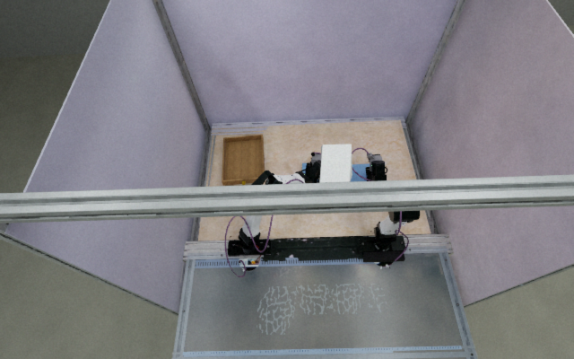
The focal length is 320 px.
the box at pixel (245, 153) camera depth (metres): 1.80
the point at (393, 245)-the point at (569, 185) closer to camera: point at (569, 185)
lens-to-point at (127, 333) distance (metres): 2.06
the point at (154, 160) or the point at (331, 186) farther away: point at (154, 160)
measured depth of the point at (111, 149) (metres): 0.94
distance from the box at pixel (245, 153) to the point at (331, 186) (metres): 1.31
